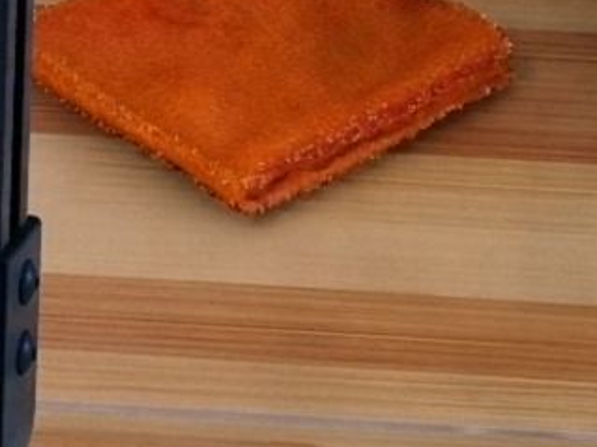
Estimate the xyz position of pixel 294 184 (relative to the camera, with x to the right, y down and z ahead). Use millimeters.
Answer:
(-1, -10, 1137)

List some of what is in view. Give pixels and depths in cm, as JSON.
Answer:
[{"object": "orange towel", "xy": [386, 70], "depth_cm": 116.7}]

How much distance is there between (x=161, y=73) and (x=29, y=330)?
36.5cm

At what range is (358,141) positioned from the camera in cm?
115.1

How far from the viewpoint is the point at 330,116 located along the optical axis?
3.761 ft

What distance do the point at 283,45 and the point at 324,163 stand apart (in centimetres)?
4.8

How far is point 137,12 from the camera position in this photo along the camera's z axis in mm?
1190

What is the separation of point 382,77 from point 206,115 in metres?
0.050

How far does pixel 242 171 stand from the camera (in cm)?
112.7

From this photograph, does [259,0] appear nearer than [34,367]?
No

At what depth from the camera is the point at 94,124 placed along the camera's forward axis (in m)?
1.163

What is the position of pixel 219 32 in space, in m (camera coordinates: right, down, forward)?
(-0.021, -0.052, 1.179)

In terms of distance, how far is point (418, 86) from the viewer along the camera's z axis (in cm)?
115.8

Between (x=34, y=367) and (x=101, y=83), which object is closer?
(x=34, y=367)

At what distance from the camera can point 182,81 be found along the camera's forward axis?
45.58 inches

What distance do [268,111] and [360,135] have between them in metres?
0.025

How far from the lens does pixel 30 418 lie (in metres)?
0.819
